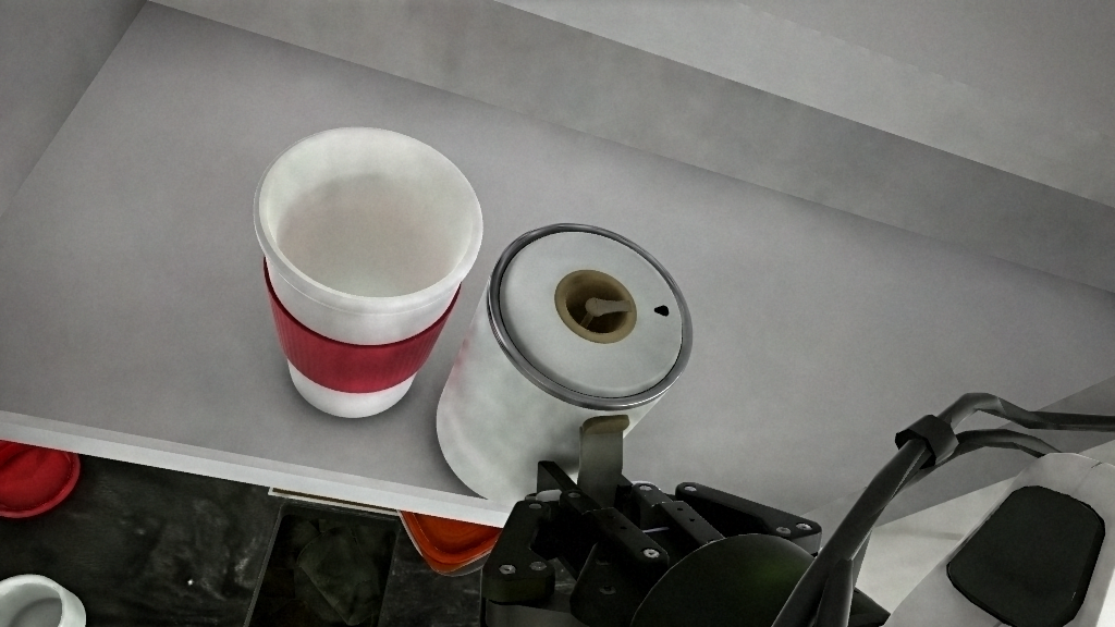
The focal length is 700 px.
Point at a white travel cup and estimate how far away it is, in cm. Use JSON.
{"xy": [407, 224], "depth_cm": 34.5}
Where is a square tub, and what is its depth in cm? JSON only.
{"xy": [440, 568], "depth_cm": 81.1}
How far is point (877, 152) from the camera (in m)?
0.546
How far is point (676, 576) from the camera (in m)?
0.192
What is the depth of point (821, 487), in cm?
45.3
